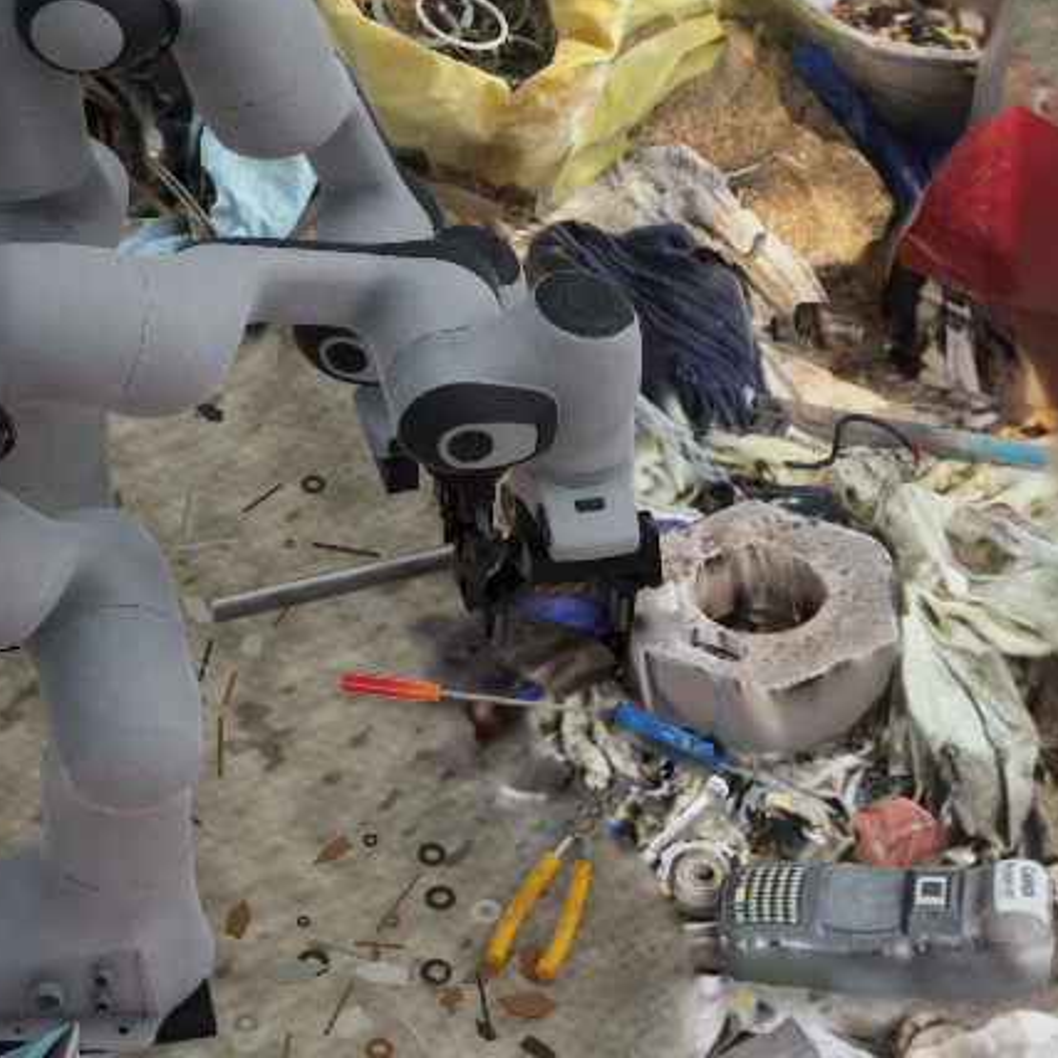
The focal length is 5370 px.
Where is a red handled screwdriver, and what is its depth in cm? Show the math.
Location: (390, 685)
Endpoints: (342, 680), (579, 710)
Size in the image = sqrt((579 - 342)^2 + (710 - 680)^2) = 239 px
Physical size: about 19.2 cm
Depth = focal length * physical size / size in the image = 5370 * 19.2 / 239 = 431.4 cm
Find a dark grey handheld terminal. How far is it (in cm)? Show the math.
Location: (838, 908)
Endpoints: (718, 930), (1054, 930)
Size in the image = 1054 - 718 = 336 px
Physical size: about 25.5 cm
Depth = focal length * physical size / size in the image = 5370 * 25.5 / 336 = 407.5 cm
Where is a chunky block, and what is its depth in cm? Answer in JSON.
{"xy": [682, 650], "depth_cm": 427.7}
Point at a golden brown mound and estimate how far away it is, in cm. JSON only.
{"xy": [754, 147], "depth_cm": 472.1}
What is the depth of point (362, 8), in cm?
464.2
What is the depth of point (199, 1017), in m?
4.055
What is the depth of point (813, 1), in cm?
466.9
